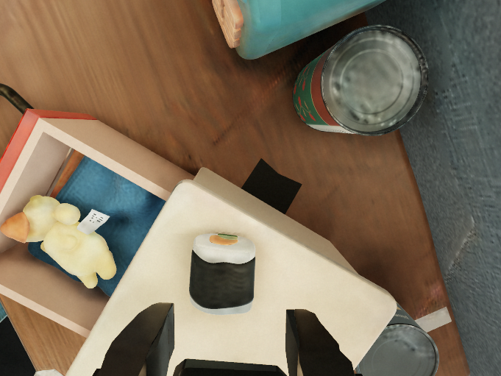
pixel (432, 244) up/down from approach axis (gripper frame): down by 1.5 cm
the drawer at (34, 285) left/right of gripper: left
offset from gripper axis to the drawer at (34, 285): left by 13.1 cm and down by 1.3 cm
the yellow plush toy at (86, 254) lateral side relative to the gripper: left
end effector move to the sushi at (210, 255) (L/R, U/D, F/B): left by 0.9 cm, up by 3.2 cm and forward by 1.0 cm
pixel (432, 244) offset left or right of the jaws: right by 18.3 cm
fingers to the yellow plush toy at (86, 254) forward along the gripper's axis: 5.6 cm
